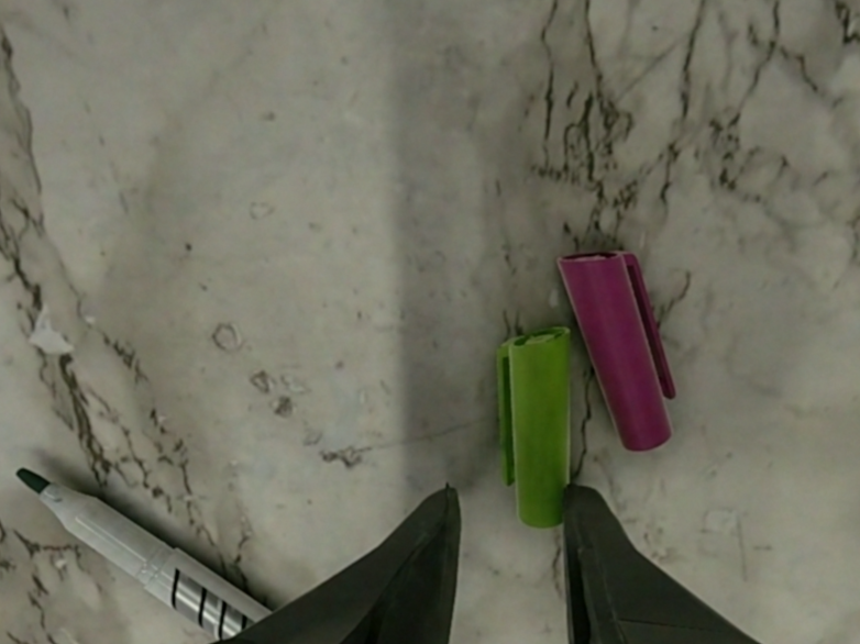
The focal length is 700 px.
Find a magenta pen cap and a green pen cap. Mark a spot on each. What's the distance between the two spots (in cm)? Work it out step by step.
Magenta pen cap: at (626, 318), depth ≈ 13.1 cm
Green pen cap: at (541, 353), depth ≈ 13.2 cm
Difference in the image plane ≈ 1.7 cm
Depth difference = 13.2 − 13.1 = 0.1 cm
Distance = √(difference in the image plane² + depth difference²) = √(1.7² + 0.1²) = 1.7 cm
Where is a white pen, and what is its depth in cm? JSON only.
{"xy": [114, 542], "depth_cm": 15.1}
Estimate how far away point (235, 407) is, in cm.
15.1
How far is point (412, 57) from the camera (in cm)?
12.9
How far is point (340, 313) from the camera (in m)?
0.144
